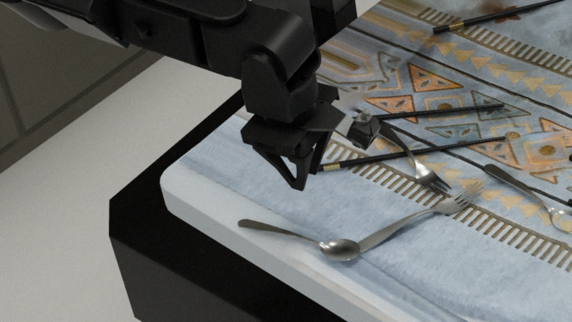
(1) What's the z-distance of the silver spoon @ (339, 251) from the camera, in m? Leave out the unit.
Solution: 1.67
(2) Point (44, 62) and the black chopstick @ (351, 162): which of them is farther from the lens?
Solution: point (44, 62)
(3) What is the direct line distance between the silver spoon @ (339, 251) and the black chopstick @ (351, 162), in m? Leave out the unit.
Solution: 0.14
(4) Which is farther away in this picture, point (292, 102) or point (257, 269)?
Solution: point (257, 269)
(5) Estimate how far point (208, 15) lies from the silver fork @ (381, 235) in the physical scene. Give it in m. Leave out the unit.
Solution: 0.35
